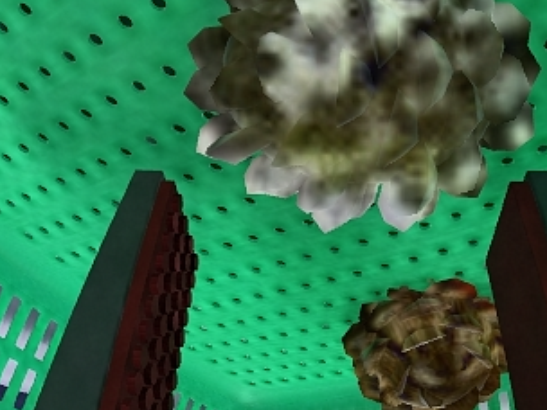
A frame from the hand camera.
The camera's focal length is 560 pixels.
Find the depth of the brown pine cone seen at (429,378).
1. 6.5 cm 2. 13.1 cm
2

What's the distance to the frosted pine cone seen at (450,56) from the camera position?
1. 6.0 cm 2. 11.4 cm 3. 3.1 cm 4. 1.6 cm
1

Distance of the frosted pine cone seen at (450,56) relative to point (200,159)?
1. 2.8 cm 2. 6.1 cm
2

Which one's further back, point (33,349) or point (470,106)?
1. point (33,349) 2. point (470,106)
1

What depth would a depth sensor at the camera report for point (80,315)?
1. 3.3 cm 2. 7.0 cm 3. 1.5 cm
2

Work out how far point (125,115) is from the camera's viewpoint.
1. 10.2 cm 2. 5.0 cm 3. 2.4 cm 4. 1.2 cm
1

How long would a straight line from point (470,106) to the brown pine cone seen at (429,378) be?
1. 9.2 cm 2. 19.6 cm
1

